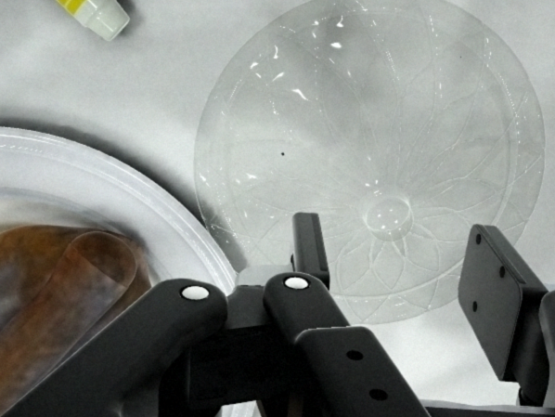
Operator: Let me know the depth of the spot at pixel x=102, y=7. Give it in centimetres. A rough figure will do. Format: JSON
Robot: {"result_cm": 21}
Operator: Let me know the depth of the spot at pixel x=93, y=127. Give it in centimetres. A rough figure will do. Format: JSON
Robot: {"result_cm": 24}
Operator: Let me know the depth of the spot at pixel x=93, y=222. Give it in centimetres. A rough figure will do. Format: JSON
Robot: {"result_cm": 25}
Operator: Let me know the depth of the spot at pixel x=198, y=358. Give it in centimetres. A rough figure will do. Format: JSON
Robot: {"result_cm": 12}
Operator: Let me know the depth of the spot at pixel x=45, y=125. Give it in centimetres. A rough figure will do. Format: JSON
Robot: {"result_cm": 24}
